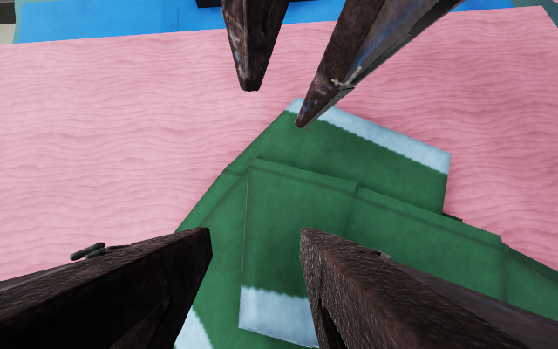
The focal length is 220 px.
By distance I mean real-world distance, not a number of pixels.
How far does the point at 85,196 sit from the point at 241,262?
4.09 inches

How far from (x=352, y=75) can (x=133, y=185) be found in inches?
5.16

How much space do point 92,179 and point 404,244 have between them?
0.170m

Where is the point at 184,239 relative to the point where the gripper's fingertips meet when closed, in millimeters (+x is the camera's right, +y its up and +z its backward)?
(-15, 3, 17)

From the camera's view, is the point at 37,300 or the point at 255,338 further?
the point at 255,338

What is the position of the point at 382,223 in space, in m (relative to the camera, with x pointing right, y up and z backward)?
(0.043, -0.021, -0.093)

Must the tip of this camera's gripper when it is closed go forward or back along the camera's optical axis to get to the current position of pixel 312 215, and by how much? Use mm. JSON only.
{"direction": "forward", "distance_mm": 22}

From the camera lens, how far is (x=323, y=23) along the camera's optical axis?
6.91 inches

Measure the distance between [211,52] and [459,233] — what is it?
18.5 cm

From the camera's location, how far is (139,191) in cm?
13.0

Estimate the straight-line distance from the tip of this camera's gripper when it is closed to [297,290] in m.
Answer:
0.032

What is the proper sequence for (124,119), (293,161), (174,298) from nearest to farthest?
(174,298) → (293,161) → (124,119)

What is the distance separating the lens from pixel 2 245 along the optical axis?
12.1 centimetres

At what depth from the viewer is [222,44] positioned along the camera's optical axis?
0.168 m

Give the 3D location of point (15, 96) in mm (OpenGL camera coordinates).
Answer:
(-182, 54, -153)

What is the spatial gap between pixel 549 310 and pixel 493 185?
67mm

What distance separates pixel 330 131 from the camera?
12.7 centimetres

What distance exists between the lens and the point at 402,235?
0.299 feet

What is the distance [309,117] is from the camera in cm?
9.3

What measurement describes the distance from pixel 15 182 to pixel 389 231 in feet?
0.682

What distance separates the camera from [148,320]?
0.049 metres

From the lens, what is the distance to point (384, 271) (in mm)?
34

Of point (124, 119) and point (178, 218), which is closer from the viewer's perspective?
point (178, 218)

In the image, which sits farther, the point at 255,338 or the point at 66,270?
the point at 255,338

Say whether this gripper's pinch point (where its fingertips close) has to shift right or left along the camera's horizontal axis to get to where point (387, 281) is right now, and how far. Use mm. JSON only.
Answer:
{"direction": "right", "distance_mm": 24}

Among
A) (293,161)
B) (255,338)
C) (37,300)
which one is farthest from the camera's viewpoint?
(293,161)

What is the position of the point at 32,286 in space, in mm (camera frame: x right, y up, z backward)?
(-32, -15, -29)
